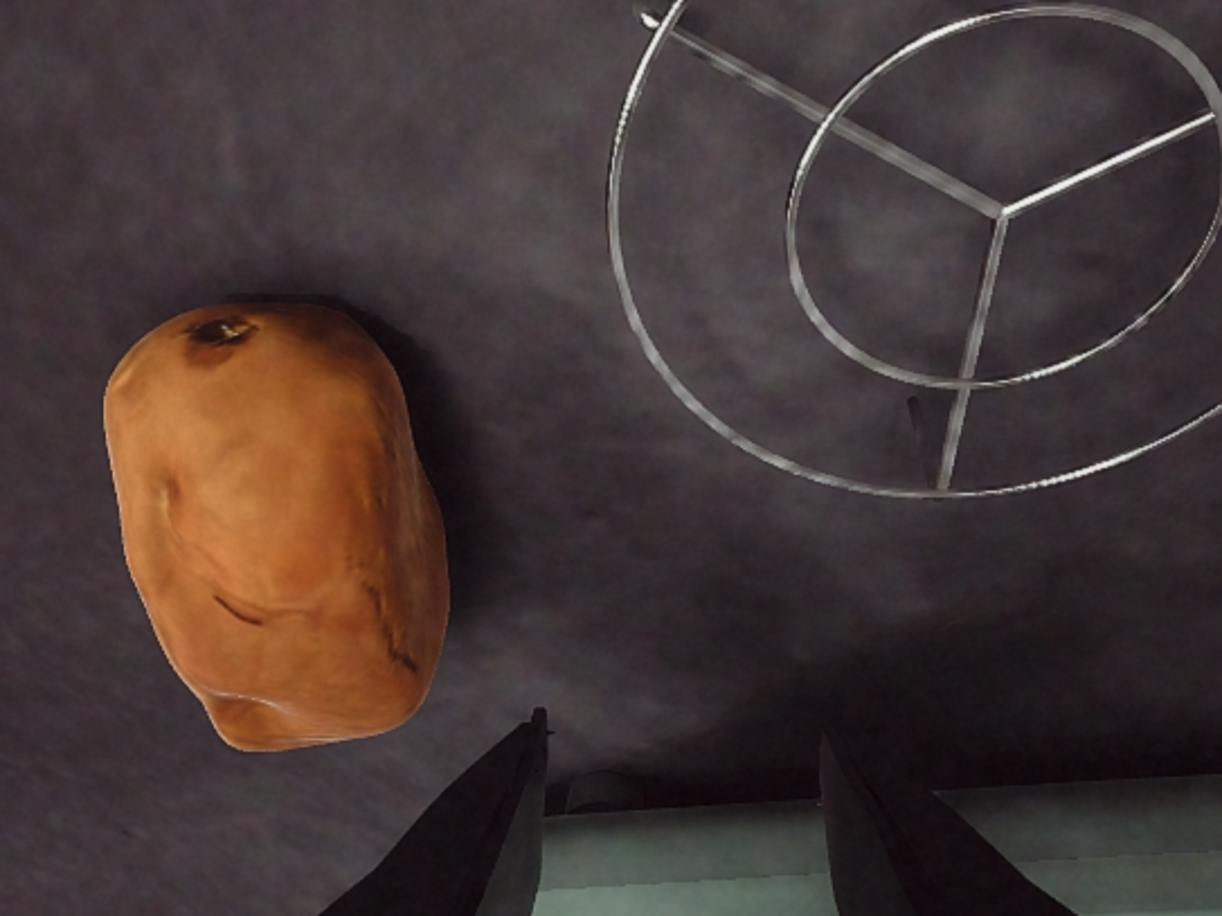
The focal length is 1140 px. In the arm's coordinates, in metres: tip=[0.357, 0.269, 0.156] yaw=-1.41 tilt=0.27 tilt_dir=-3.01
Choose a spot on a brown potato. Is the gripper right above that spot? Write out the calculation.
Brown potato: at (302, 473)
Where the gripper would land: (677, 322)
Offset right in the image ≈ -0.060 m
Offset up in the image ≈ 0.001 m
Image right, in the arm's axes = (cos(yaw), sin(yaw)) = (cos(-1.41), sin(-1.41)) = (0.160, -0.987)
Image up, in the arm's axes = (-sin(yaw), cos(yaw)) = (0.987, 0.160)
Move = offset right × image right + offset up × image up = -0.060 × (0.160, -0.987) + 0.001 × (0.987, 0.160) = (-0.009, 0.059) m
Goal = tip + move = (0.357, 0.269) + (-0.009, 0.059) = (0.348, 0.328) m
Length of the move = √((-0.009)² + 0.059²) = 0.060 m
Lined up (within 0.02 m)? 0.060 ≥ 0.02, so no
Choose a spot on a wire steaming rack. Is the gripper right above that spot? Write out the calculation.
Wire steaming rack: at (937, 178)
Where the gripper would land: (677, 322)
Offset right in the image ≈ 0.034 m
Offset up in the image ≈ 0.046 m
Image right, in the arm's axes = (cos(yaw), sin(yaw)) = (cos(-1.41), sin(-1.41)) = (0.160, -0.987)
Image up, in the arm's axes = (-sin(yaw), cos(yaw)) = (0.987, 0.160)
Move = offset right × image right + offset up × image up = 0.034 × (0.160, -0.987) + 0.046 × (0.987, 0.160) = (0.051, -0.026) m
Goal = tip + move = (0.357, 0.269) + (0.051, -0.026) = (0.408, 0.243) m
Length of the move = √(0.051² + (-0.026)²) = 0.057 m
Lined up (within 0.02 m)? 0.057 ≥ 0.02, so no
